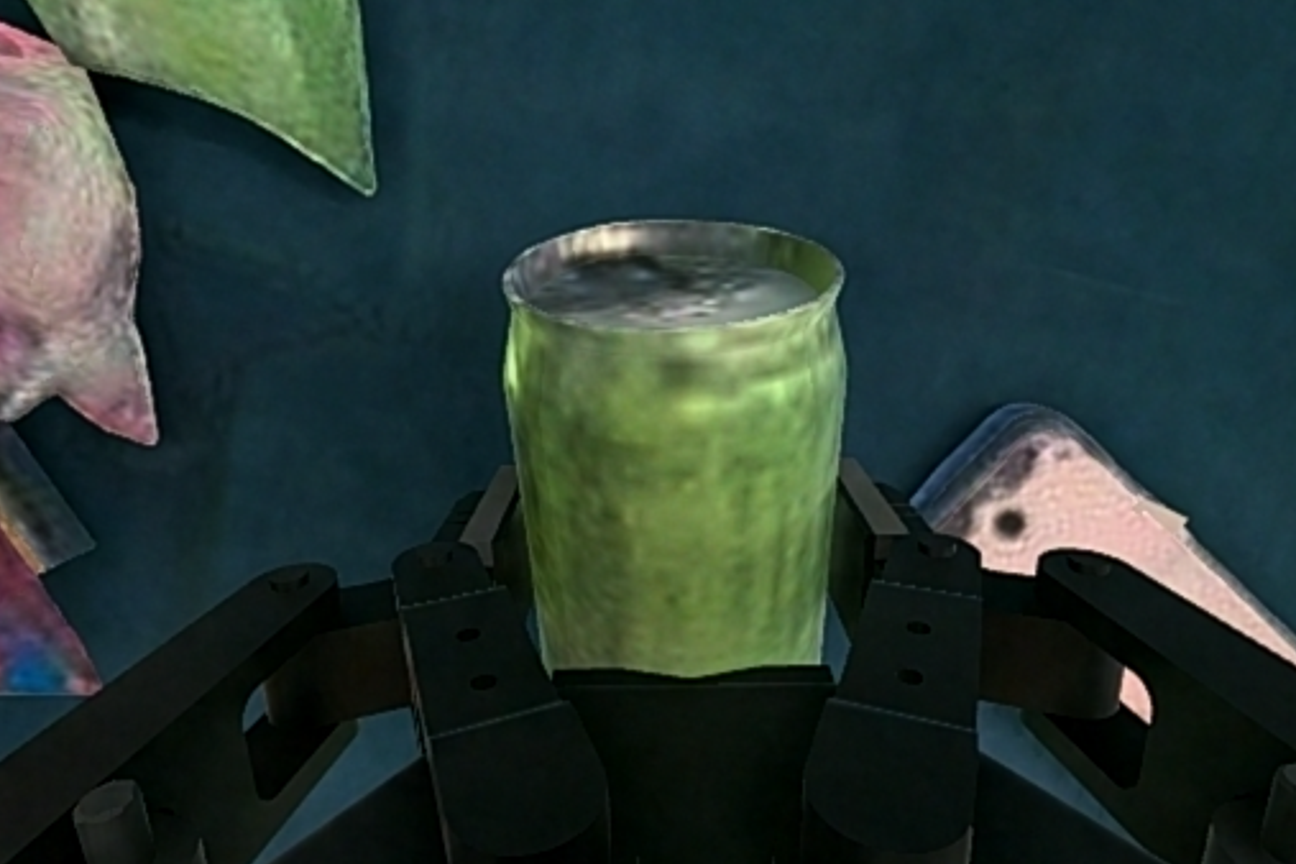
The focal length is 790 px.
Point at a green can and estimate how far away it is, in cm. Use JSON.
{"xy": [653, 343], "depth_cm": 10.2}
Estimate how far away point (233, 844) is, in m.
0.088
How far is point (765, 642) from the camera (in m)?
0.128
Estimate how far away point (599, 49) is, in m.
0.209
